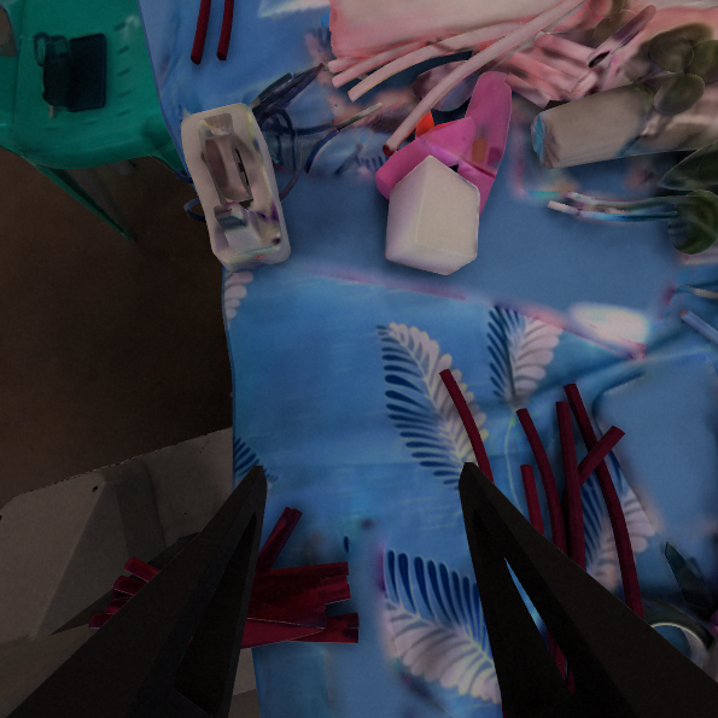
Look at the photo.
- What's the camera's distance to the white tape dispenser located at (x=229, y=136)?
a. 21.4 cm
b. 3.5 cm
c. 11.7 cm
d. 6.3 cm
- a. 21.4 cm
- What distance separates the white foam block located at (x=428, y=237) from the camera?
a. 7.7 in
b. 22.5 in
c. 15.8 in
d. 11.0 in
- a. 7.7 in
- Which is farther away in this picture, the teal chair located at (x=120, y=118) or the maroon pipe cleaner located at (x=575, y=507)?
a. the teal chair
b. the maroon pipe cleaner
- a. the teal chair
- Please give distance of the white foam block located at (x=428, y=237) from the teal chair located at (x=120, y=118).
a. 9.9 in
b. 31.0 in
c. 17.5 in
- b. 31.0 in
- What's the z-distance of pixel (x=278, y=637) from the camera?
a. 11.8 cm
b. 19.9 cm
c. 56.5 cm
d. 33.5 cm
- b. 19.9 cm
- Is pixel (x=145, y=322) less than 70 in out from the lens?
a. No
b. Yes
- b. Yes
